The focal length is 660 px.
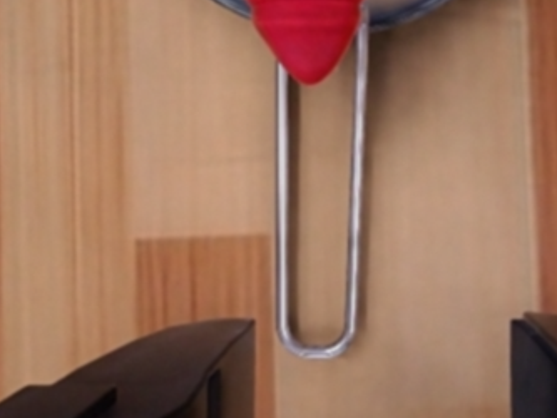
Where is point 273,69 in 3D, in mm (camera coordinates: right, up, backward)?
(-1, 32, -150)

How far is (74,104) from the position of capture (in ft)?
0.522

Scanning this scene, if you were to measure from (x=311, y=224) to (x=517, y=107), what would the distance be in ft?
0.176

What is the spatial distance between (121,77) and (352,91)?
0.174 feet

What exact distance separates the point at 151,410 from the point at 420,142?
0.309 feet

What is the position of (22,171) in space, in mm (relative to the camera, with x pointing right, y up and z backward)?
(-57, 10, -162)

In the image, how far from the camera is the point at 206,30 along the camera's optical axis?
152 millimetres

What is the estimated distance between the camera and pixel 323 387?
6.13 inches

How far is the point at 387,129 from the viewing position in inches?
5.80

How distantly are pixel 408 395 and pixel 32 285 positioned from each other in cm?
8.9

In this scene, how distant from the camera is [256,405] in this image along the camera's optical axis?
0.520ft

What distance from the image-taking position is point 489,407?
0.150 metres

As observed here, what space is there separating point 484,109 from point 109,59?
87mm

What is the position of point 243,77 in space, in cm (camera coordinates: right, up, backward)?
(-0.8, 3.0, -15.2)

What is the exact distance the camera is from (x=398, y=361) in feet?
0.499

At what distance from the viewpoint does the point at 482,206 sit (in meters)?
0.146

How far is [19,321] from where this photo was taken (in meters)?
0.166

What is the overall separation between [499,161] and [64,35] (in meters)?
0.104
